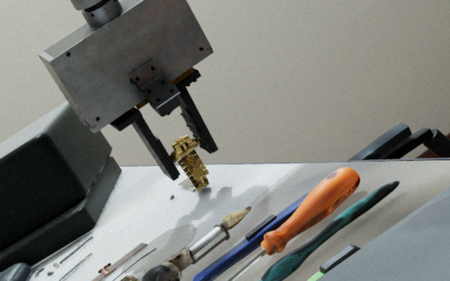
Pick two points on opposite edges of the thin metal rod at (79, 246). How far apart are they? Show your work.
Real size ≈ 5.0 cm
Edge pixels: (60, 264), (92, 236)
Size in pixels = √((92 - 60)² + (264 - 236)²) = 43 px
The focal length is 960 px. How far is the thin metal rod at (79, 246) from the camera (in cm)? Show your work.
Distance from the camera = focal length × real size / size in pixels = 960 × 5.0 / 43 = 111.6 cm
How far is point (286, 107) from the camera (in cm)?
284.9
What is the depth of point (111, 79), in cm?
90.3
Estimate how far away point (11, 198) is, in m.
1.20
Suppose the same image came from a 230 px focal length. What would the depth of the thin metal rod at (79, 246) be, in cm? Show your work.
Distance from the camera = focal length × real size / size in pixels = 230 × 5.0 / 43 = 26.7 cm
